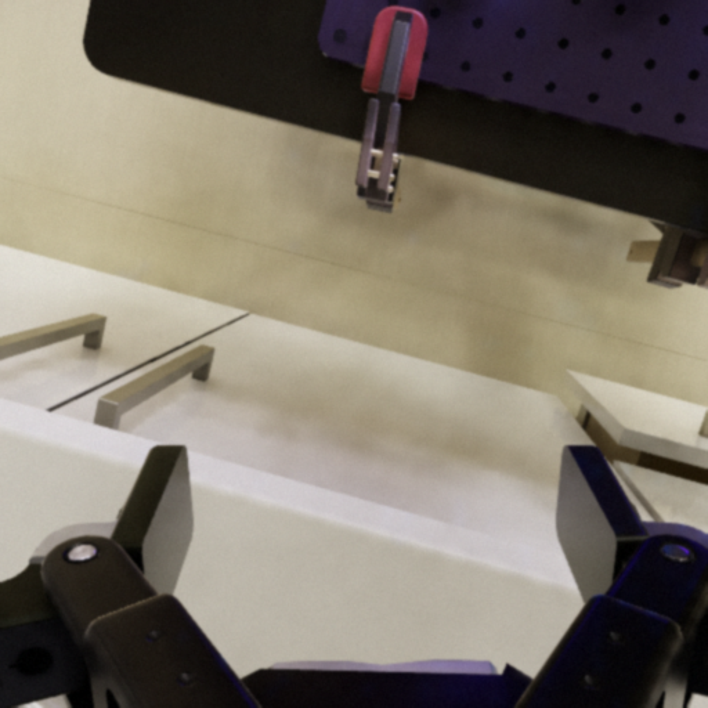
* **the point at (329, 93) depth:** 19.1 inches
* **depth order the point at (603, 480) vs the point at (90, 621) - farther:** the point at (603, 480)
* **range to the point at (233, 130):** 47.8 inches
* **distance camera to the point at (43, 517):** 16.6 inches
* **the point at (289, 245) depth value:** 48.6 inches
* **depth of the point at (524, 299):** 47.9 inches
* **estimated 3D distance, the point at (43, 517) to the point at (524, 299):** 36.0 inches
